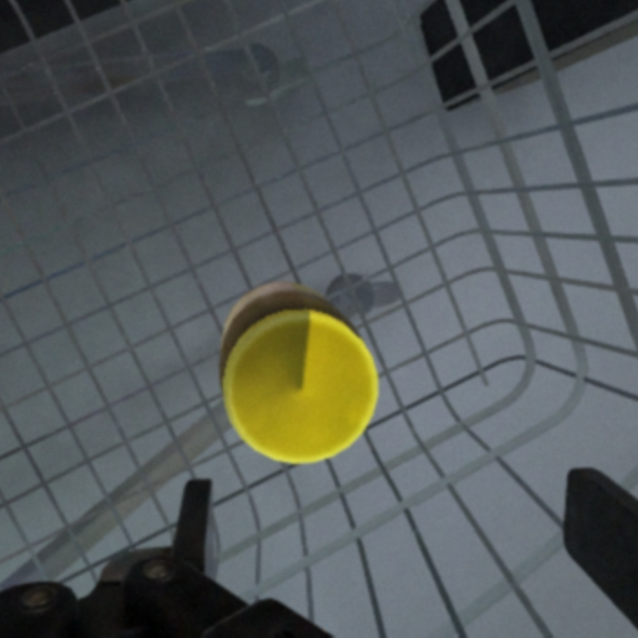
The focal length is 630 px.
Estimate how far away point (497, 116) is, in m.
0.29
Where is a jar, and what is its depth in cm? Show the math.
Location: (281, 367)
Opposite edges: (223, 395), (366, 348)
Apparent size = √((366 - 223)² + (395 - 348)²) = 151 px
True size ≈ 6.1 cm
Distance = focal length × true size / apparent size = 630 × 6.1 / 151 = 25.5 cm
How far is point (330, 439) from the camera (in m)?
0.26
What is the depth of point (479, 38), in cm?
62.7
